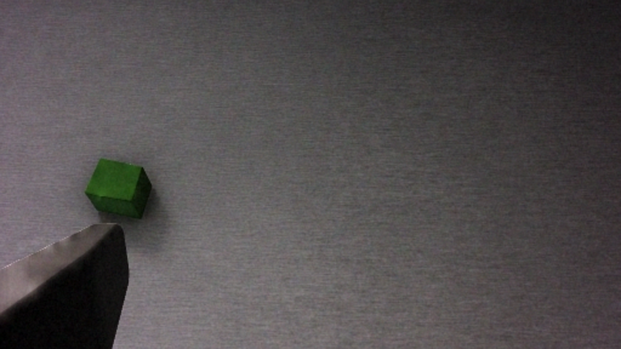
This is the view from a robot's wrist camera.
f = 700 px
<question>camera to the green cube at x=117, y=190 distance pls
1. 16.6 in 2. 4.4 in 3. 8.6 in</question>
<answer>1</answer>
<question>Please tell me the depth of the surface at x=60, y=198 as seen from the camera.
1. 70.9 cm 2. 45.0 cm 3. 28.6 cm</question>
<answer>2</answer>
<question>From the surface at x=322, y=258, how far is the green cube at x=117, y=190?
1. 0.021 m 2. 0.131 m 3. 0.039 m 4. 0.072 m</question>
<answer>2</answer>
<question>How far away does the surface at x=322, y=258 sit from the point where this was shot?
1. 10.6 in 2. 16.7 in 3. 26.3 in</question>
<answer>2</answer>
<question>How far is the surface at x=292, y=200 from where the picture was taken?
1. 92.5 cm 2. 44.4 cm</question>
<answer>2</answer>
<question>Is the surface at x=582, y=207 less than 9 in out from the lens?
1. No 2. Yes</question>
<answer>1</answer>
